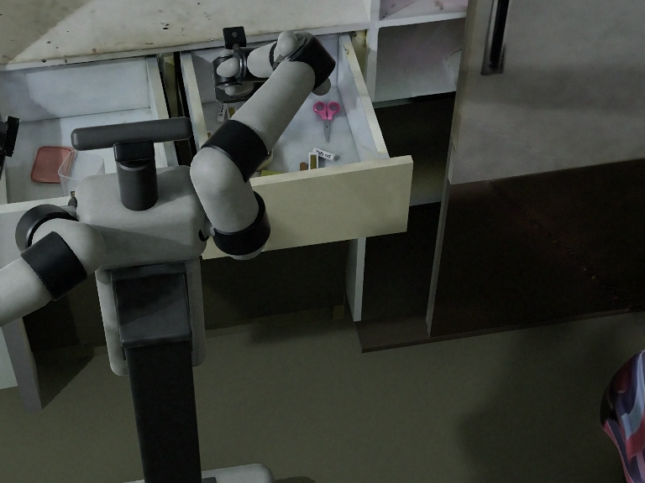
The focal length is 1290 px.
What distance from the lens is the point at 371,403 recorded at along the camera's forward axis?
3.369 meters

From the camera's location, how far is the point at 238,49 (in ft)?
7.699

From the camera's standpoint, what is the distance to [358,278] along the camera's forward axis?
11.154ft

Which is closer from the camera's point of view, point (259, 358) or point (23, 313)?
point (23, 313)

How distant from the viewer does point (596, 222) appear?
3.255 meters

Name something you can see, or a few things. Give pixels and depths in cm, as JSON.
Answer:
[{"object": "pink scissors", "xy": [327, 131], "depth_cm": 277.4}]

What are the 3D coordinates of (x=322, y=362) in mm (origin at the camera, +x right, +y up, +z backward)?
(1, -325, -3451)

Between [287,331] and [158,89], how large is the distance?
3.516 ft

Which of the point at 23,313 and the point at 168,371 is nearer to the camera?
the point at 23,313

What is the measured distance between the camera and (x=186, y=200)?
2.005 m

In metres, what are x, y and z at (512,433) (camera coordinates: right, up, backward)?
(0.490, -0.494, -3.320)

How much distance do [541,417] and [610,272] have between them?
43.0 cm

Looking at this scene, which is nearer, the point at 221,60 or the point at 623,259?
the point at 221,60

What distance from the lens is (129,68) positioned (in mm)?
2714

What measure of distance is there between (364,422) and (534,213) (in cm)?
69.4

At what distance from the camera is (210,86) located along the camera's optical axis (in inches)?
110.06

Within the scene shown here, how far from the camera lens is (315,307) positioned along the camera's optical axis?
3450 millimetres

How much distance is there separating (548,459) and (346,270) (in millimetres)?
710
